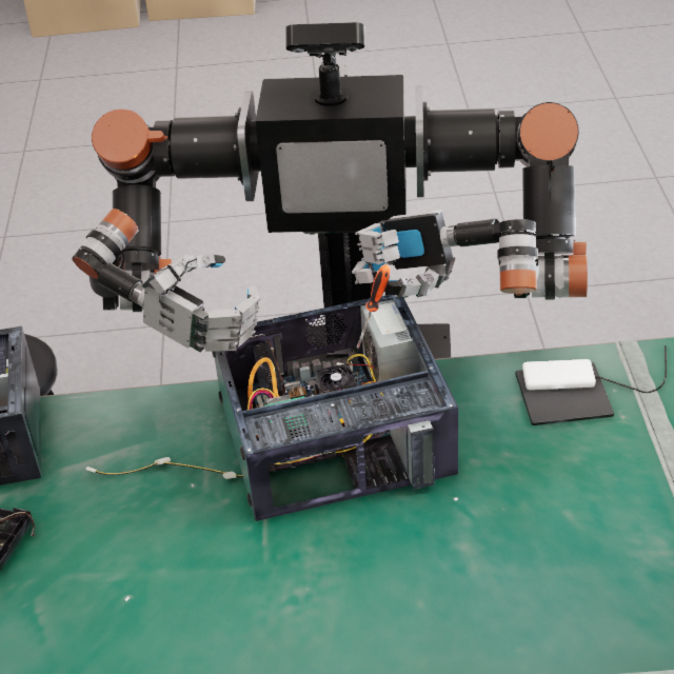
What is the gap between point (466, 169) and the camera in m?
2.634

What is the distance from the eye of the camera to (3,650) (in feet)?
7.159

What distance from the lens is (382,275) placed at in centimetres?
237.4

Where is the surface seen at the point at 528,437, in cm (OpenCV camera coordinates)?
(38.7, 20.4, 251.0)

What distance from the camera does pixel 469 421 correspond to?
8.382ft

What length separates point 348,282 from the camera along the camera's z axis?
10.265 ft

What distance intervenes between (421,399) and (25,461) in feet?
2.618

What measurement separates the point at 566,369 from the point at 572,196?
36.5cm

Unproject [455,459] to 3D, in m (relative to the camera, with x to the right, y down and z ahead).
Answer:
(0.231, 0.239, 2.415)

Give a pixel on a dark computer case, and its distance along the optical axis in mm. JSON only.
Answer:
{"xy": [297, 423], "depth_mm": 2339}

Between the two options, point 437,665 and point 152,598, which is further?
point 152,598

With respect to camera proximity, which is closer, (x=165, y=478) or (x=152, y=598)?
(x=152, y=598)

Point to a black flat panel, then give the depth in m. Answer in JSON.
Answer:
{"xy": [576, 407], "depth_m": 2.557}

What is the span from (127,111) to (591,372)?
1126 mm

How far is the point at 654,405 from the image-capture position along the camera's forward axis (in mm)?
2556

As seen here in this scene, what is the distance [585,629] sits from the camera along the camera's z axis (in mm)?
2145

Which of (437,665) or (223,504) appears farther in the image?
(223,504)

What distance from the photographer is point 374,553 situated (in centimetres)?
230.2

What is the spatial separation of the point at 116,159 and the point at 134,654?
1039 mm
